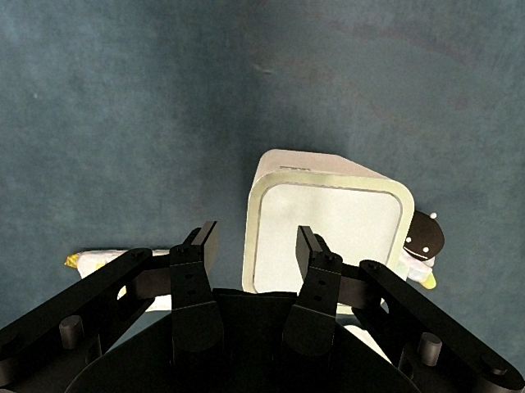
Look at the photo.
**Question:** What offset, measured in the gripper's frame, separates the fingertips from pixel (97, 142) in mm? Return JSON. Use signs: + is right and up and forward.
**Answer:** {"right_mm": -234, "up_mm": 52, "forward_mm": 212}

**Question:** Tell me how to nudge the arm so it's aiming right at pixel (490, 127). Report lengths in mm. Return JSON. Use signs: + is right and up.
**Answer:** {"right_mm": 318, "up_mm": 73}

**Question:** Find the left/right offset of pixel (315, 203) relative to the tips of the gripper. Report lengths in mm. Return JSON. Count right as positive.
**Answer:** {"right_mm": 47}

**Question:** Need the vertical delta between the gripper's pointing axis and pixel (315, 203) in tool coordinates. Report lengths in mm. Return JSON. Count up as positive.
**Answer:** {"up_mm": 9}

